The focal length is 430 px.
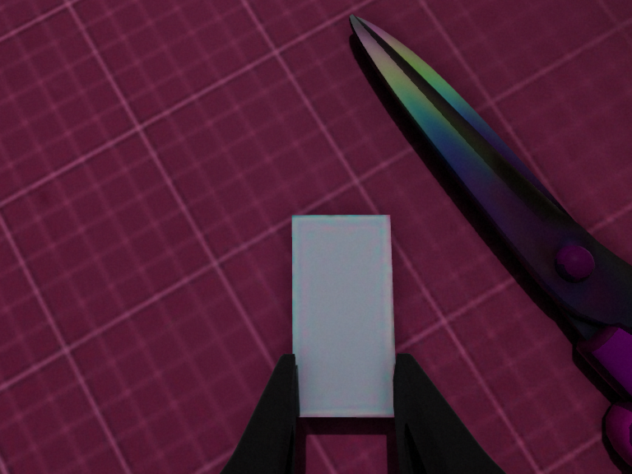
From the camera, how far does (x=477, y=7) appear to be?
14.2cm

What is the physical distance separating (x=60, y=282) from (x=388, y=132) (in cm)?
11.1

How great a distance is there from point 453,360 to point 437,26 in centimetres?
10.6

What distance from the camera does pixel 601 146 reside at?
0.444 feet

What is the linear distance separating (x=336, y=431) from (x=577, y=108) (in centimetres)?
12.5

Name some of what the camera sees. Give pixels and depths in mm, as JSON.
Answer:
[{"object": "white paper rectangle", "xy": [354, 246], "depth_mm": 111}, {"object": "purple-handled scissors", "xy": [604, 318], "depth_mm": 119}]

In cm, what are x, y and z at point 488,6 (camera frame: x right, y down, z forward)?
(5.7, -7.6, 14.2)

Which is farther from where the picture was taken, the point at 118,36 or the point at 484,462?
the point at 118,36

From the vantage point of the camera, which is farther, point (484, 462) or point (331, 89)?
point (331, 89)

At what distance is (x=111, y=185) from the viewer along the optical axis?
0.135 metres

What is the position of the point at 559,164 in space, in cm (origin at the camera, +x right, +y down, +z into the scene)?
(7.6, -2.3, 13.5)

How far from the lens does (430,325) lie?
0.128 meters

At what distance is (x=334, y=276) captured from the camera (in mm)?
110

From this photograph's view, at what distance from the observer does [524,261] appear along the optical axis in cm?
12.2

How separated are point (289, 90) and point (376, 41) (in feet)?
0.101

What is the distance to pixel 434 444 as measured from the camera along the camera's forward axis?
0.072 m

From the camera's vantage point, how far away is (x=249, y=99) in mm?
138

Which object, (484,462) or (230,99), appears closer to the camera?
(484,462)
